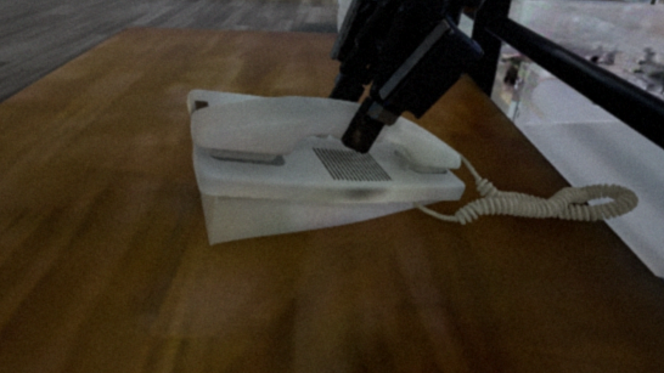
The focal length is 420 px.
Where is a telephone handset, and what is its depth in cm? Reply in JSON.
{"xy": [220, 133], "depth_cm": 25.3}
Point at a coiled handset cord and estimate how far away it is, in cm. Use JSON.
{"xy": [570, 195], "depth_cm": 34.3}
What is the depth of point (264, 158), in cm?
28.0
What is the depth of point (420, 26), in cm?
26.6
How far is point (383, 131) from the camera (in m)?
0.303
